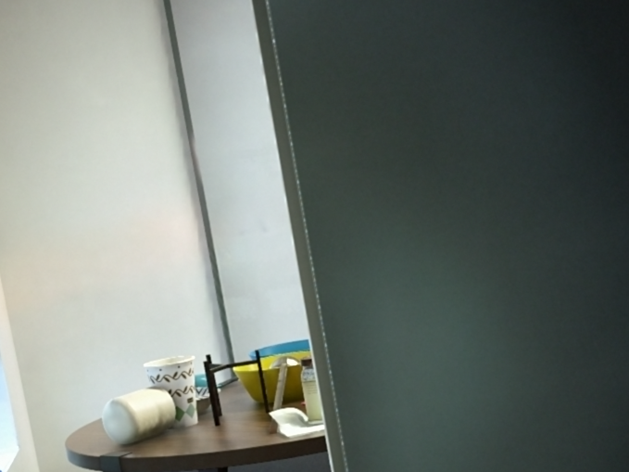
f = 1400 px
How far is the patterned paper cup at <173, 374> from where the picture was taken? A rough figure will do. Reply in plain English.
The camera is separated from the patterned paper cup at <173, 374> by 236 cm.
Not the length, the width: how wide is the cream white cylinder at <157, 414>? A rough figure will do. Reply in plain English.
The cream white cylinder at <157, 414> measures 8 cm across.
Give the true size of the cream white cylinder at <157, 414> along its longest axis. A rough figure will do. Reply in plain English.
Taking its longest dimension, the cream white cylinder at <157, 414> measures about 12 cm.
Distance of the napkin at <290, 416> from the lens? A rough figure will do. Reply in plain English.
As far as I can tell, the napkin at <290, 416> is 220 cm from the camera.
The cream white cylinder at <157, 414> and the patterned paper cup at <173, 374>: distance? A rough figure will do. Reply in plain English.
A straight line from the cream white cylinder at <157, 414> to the patterned paper cup at <173, 374> would be 8 cm long.
